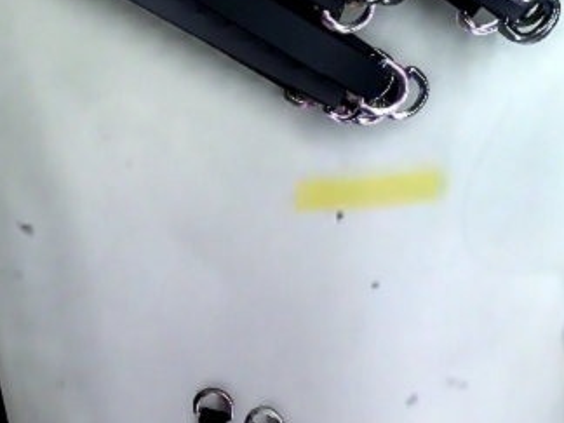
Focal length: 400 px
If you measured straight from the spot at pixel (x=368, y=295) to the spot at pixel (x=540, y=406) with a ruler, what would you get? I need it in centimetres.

About 13.6 cm.

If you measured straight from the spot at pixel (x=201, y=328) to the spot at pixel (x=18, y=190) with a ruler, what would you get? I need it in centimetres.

About 12.8 cm.

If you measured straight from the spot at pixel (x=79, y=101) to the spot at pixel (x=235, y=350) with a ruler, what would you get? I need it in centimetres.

About 16.6 cm.

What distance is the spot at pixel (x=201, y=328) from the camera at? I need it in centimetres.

About 22.8 cm.

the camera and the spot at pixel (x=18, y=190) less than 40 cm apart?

Yes.

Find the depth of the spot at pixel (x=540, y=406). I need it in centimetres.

About 30.0 cm.

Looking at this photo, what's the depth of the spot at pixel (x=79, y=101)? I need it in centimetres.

About 18.1 cm.

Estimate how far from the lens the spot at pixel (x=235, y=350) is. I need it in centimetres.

About 23.7 cm.

